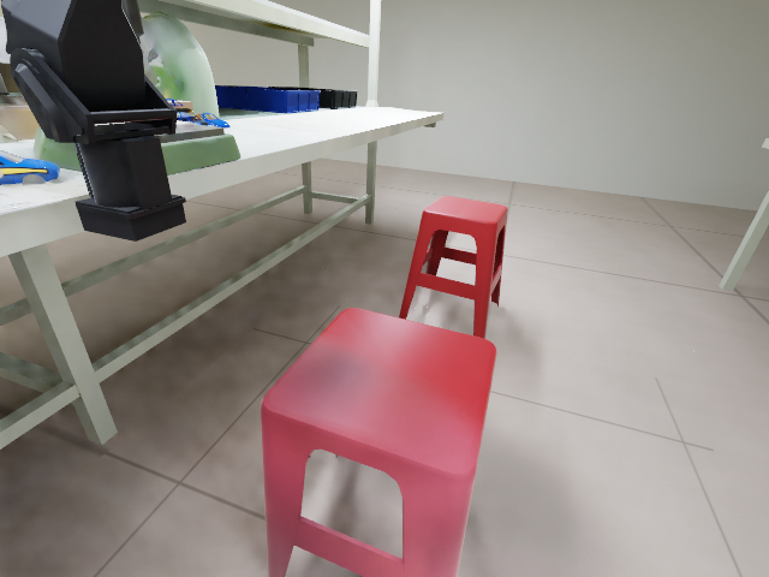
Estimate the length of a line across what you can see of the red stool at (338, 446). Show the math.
Real span ≈ 29.4 cm
Endpoints: (261, 433), (477, 471)
Span in the image = √((477 - 261)² + (471 - 433)²) = 219 px
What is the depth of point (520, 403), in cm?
119.5
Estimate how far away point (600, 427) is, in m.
1.13
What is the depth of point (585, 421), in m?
1.14
